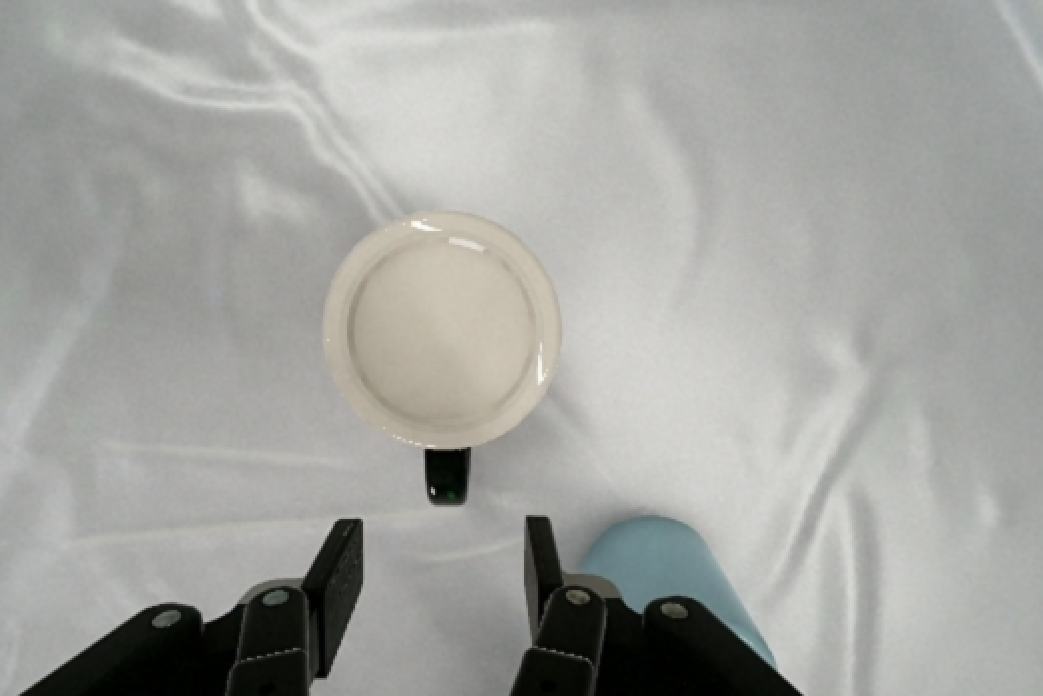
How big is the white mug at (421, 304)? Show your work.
Physical size ≈ 8.7 cm
Endpoints: (365, 237), (519, 422)
Apparent size = √((519 - 365)² + (422 - 237)²) = 241 px
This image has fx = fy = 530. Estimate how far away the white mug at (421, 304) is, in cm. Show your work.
Depth = focal length × physical size / apparent size = 530 × 8.7 / 241 = 19.1 cm
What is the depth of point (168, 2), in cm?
25.8
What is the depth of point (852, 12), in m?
0.27
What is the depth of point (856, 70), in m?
0.27
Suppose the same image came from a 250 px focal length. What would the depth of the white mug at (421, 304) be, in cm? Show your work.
Depth = focal length × physical size / apparent size = 250 × 8.7 / 241 = 9.0 cm
